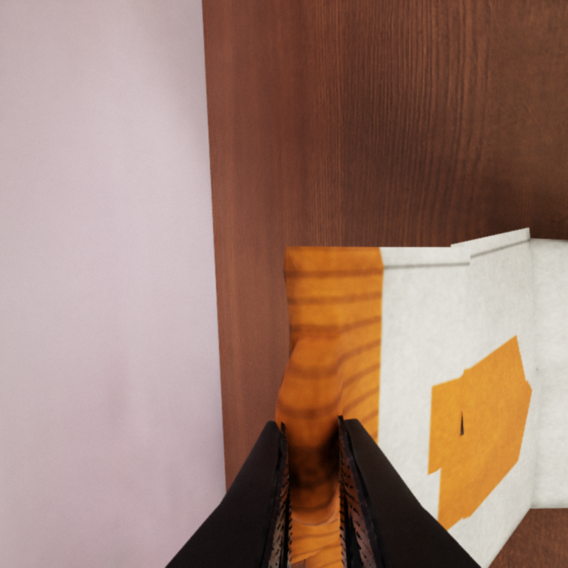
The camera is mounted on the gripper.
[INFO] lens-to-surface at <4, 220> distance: 26 centimetres
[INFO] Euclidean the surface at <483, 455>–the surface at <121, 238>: 29 centimetres
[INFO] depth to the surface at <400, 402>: 13 centimetres
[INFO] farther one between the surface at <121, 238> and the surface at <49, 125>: the surface at <121, 238>
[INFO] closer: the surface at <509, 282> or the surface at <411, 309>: the surface at <411, 309>
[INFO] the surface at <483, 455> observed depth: 17 centimetres
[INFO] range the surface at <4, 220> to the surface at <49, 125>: 7 centimetres
